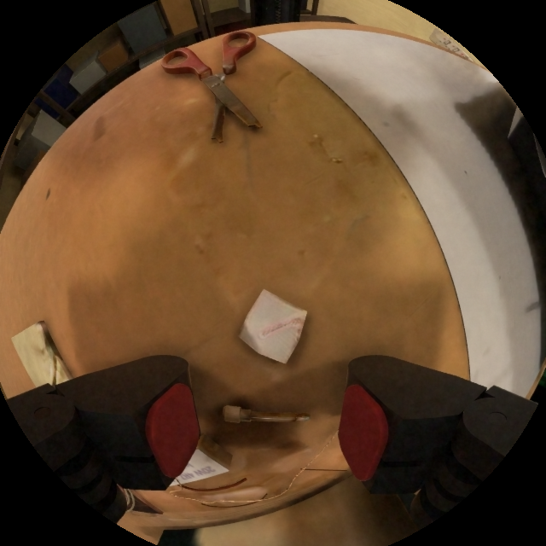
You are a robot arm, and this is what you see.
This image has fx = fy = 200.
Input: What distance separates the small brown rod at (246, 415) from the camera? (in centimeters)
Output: 7.8 cm.
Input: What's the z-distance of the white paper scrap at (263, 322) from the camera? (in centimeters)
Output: 8.5 cm.
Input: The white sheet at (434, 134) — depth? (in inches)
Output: 3.5 in.
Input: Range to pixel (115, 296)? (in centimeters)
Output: 8.6 cm.
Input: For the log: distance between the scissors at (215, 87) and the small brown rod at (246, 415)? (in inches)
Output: 7.2 in.
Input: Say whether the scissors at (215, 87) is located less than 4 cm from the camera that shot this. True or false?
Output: False.
